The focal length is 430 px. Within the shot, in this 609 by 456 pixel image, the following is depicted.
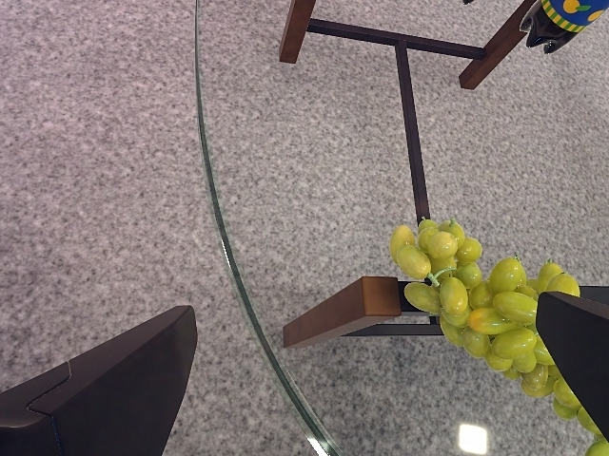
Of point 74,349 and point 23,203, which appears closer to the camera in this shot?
point 74,349

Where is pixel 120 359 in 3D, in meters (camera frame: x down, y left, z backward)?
(0.023, 0.032, -0.074)

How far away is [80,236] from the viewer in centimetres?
68.2

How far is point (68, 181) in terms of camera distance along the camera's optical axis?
2.317 ft

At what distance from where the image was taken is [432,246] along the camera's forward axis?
1.054 ft

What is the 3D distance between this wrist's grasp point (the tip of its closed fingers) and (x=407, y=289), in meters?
0.248

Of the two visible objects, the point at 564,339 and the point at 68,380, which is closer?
the point at 68,380

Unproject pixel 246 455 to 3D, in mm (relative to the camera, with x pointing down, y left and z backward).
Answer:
(338, 85, -634)

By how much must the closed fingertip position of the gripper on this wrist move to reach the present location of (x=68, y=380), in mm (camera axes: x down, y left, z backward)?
(1, 52, 41)

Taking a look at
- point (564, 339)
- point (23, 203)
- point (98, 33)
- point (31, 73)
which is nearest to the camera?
point (564, 339)

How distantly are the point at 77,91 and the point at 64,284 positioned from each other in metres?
0.351

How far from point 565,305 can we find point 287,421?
0.642 metres

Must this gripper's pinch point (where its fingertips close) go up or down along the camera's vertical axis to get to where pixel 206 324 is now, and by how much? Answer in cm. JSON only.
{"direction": "down", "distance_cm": 13.1}

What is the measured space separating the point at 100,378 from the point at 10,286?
2.292 ft

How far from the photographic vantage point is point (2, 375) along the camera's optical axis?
1.950ft

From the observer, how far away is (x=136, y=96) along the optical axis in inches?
31.03

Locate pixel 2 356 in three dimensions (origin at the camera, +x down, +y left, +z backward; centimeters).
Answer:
(18.2, 42.6, -60.2)

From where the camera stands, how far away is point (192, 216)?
737mm

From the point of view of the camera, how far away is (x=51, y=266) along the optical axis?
65.7 centimetres

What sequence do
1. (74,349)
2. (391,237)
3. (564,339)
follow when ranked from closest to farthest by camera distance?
(564,339) < (391,237) < (74,349)

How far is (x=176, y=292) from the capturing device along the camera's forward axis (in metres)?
0.688

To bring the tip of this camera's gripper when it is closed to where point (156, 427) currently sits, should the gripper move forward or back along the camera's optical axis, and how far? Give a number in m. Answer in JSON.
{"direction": "back", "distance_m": 0.024}

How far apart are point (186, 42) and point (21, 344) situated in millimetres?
616

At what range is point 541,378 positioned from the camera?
33.1cm

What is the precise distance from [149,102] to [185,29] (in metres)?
0.189

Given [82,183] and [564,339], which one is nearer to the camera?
[564,339]
